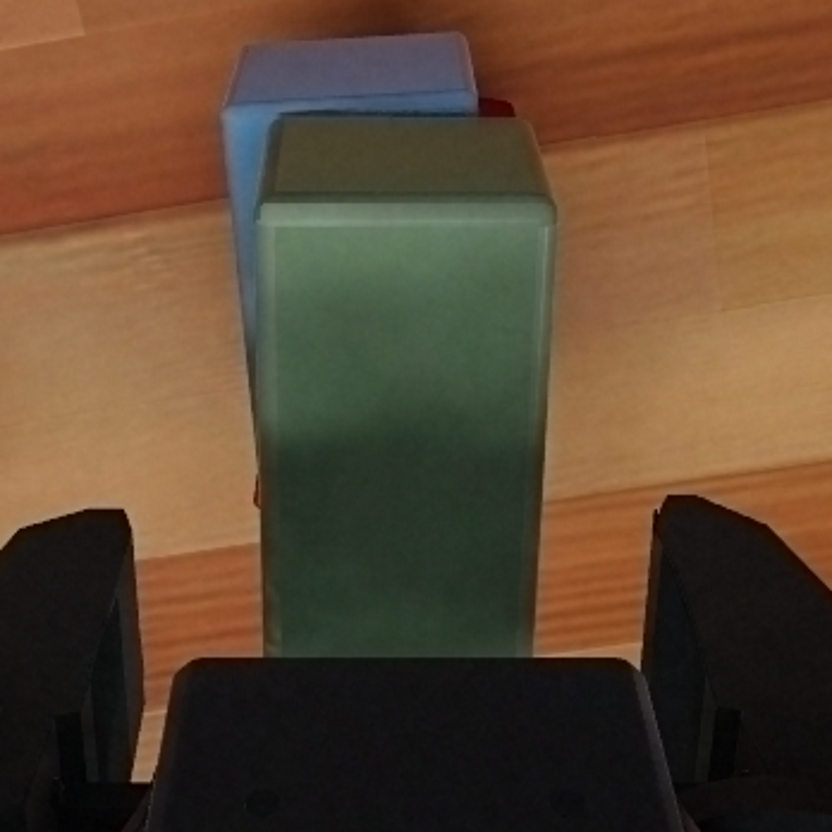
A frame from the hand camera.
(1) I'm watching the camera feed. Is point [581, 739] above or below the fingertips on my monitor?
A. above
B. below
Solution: B
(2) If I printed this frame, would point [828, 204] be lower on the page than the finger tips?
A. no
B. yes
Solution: A
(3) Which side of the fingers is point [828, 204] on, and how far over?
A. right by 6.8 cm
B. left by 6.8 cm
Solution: A
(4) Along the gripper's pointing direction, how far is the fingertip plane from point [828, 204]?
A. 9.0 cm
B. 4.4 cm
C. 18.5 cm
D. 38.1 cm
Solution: A
